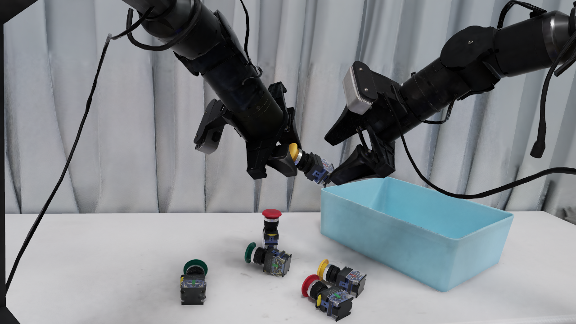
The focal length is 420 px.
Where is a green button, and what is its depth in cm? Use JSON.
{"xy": [278, 266], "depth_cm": 71.9}
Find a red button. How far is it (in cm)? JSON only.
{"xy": [331, 306], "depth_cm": 61.3}
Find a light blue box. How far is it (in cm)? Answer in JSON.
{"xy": [448, 249], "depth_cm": 68.7}
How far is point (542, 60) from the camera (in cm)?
43.9
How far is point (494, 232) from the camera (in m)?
0.776
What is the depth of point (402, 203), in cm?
101.8
